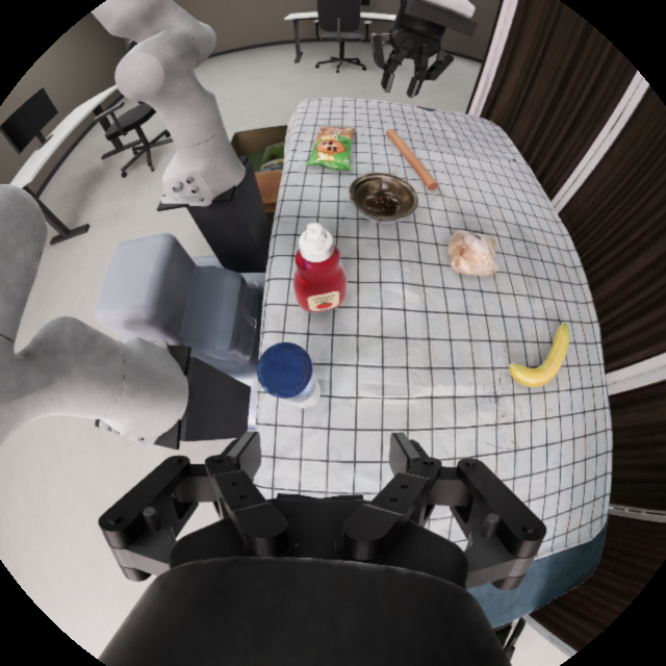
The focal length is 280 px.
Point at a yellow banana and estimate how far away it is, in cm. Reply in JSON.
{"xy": [520, 373], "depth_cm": 37.5}
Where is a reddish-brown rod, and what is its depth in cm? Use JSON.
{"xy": [408, 151], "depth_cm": 54.7}
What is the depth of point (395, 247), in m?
0.48
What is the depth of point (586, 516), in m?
0.29
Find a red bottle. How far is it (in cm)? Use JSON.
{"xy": [317, 287], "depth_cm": 35.2}
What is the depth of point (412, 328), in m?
0.43
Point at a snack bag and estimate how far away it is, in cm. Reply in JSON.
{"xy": [335, 147], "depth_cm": 53.9}
